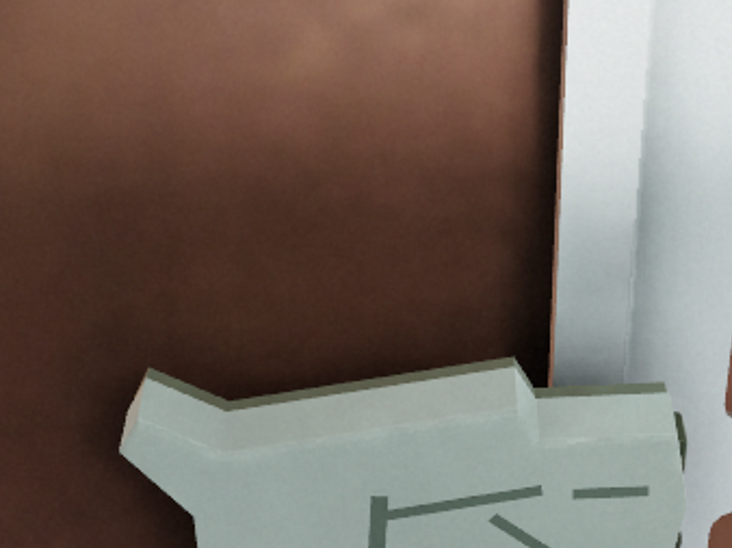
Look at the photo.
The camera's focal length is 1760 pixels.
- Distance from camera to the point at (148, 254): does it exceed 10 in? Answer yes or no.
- No
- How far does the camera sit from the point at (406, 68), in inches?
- 4.5 in.
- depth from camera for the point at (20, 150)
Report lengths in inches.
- 4.4 in from the camera.
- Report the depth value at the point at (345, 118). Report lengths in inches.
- Close to 4.5 in.
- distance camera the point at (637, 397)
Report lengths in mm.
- Looks like 110 mm.
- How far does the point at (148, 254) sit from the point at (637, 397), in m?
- I'd say 0.034 m.
